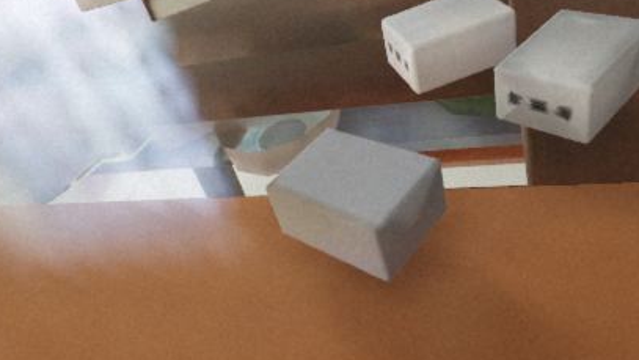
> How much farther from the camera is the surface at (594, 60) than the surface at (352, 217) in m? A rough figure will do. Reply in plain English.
How much farther the surface at (594, 60) is than the surface at (352, 217) from the camera: 0.02 m.
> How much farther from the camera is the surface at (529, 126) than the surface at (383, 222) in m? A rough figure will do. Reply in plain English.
How much farther the surface at (529, 126) is than the surface at (383, 222) from the camera: 0.03 m.
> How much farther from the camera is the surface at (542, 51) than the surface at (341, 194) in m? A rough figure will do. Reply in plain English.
How much farther the surface at (542, 51) is than the surface at (341, 194) from the camera: 0.02 m.
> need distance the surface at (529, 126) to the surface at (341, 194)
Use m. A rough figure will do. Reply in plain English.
The surface at (529, 126) and the surface at (341, 194) sit about 0.06 m from each other.
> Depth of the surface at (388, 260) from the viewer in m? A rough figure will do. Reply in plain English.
The depth at the surface at (388, 260) is 0.12 m.
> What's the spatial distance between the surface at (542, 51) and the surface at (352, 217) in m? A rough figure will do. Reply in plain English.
A string stretched from the surface at (542, 51) to the surface at (352, 217) would measure 0.07 m.
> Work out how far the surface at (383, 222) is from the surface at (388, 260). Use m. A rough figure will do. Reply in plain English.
Measured in 3D, the distance from the surface at (383, 222) to the surface at (388, 260) is 0.01 m.
